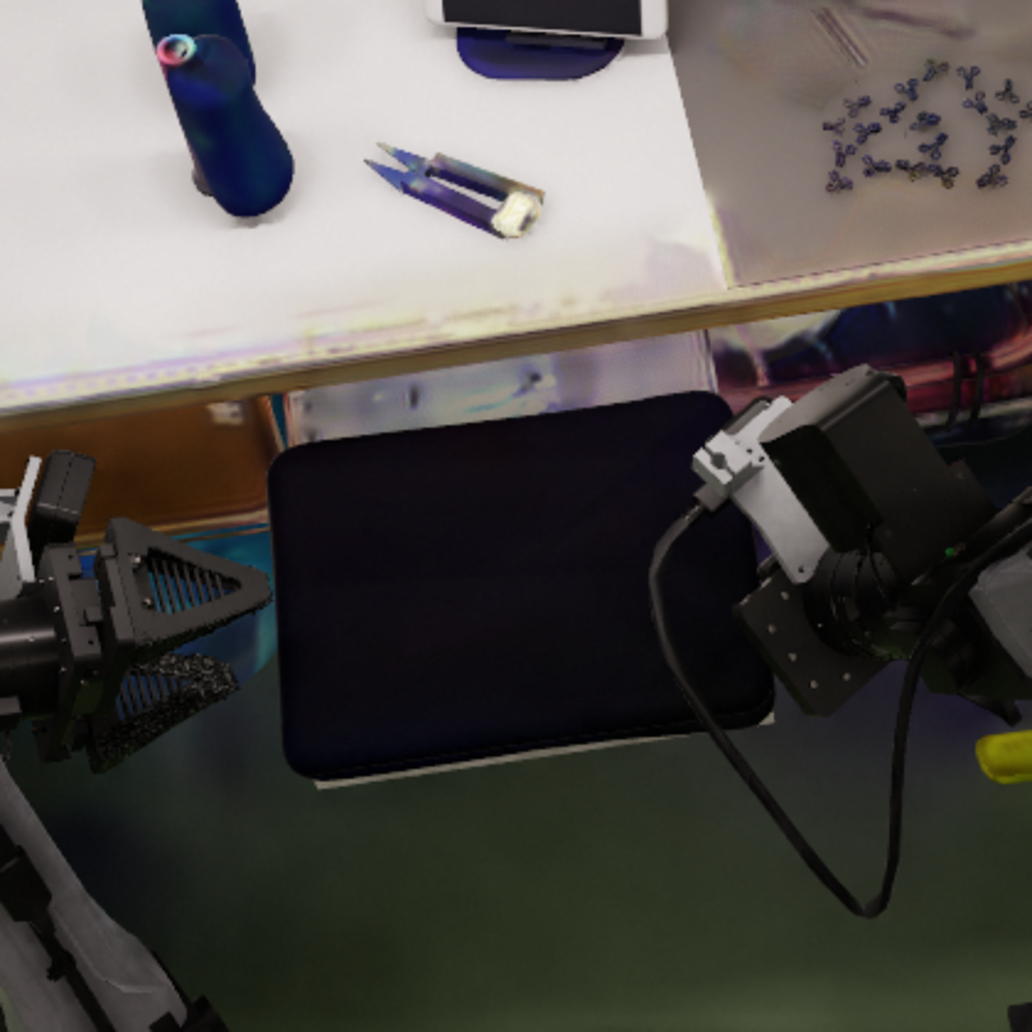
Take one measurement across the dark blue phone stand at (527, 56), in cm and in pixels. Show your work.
Actual size ~ 7.9 cm
Endpoints: (457, 51), (611, 62)
Size in pixels = sqrt((611 - 457)**2 + (62 - 51)**2) = 154 px
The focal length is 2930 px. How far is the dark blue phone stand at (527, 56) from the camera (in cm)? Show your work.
Distance = focal length * actual size / size in pixels = 2930 * 7.9 / 154 = 150.3 cm
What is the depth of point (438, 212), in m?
1.441
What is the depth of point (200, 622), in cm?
133.0
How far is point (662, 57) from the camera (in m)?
1.474
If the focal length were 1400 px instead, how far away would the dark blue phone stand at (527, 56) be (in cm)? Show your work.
Distance = focal length * actual size / size in pixels = 1400 * 7.9 / 154 = 71.8 cm
